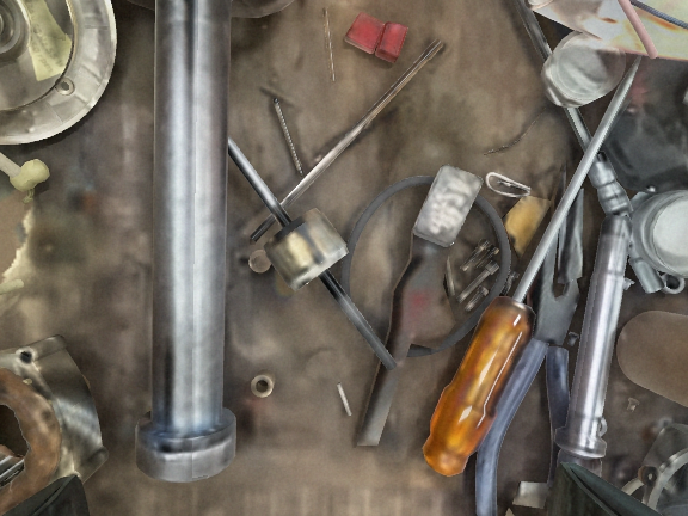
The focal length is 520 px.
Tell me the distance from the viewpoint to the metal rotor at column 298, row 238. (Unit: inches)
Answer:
About 10.1 in.
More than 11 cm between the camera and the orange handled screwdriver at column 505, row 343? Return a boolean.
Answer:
True
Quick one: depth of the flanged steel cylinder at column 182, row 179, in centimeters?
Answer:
About 24.0 cm.
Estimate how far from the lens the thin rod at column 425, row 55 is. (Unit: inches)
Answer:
About 11.5 in.
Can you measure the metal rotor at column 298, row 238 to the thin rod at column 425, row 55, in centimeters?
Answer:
About 12.8 cm.
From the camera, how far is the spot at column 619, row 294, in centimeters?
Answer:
About 28.7 cm.
